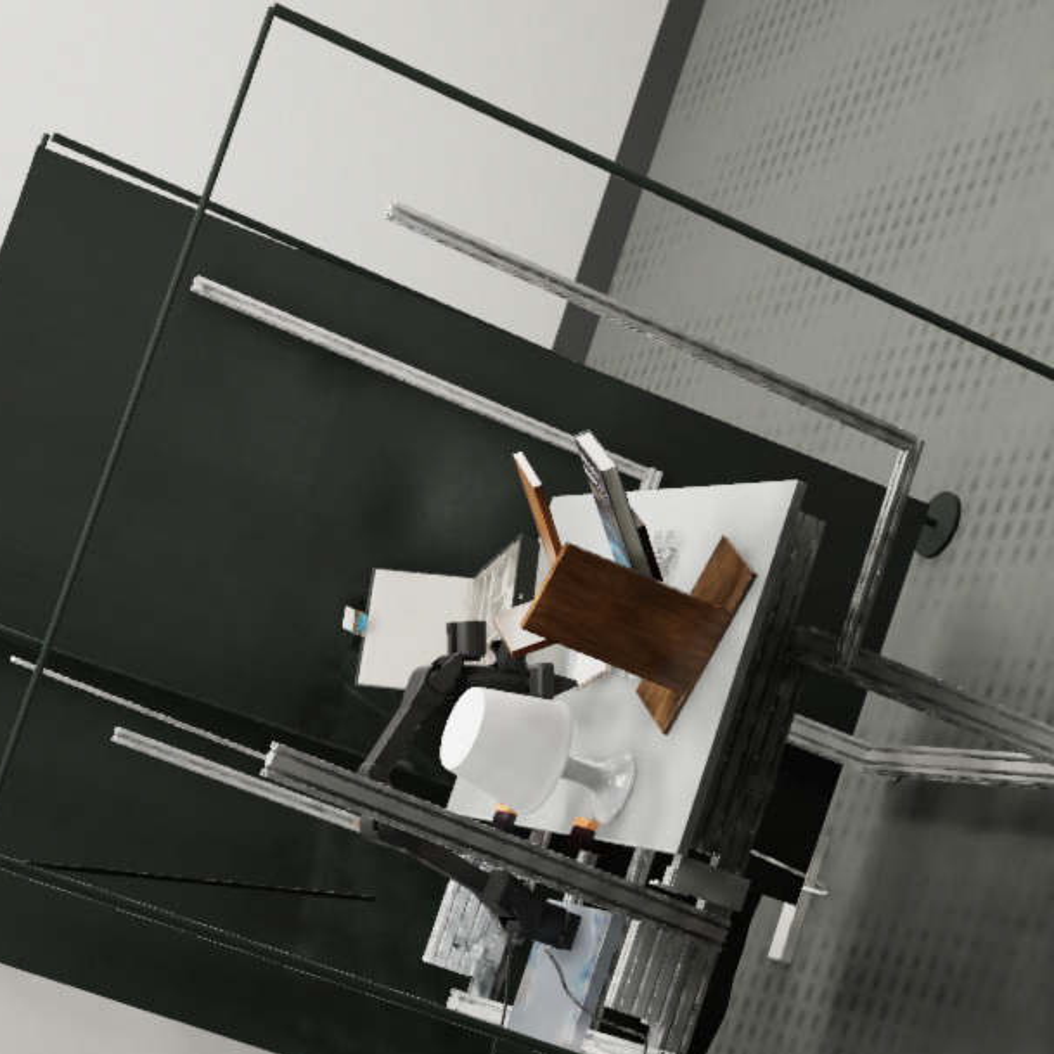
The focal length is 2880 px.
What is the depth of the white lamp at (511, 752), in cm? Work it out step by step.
Physical size: about 31.6 cm
Edge pixels: (441, 740), (636, 775)
Size in pixels = sqrt((636 - 441)^2 + (775 - 740)^2) = 198 px
Distance = focal length * physical size / size in pixels = 2880 * 31.6 / 198 = 459.6 cm
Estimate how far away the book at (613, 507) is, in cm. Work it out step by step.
Physical size: about 23.2 cm
Edge pixels: (588, 431), (634, 569)
Size in pixels = sqrt((634 - 588)^2 + (569 - 431)^2) = 145 px
Distance = focal length * physical size / size in pixels = 2880 * 23.2 / 145 = 460.8 cm
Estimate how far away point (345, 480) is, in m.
5.22
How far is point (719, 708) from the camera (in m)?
4.41
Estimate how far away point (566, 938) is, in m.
4.80
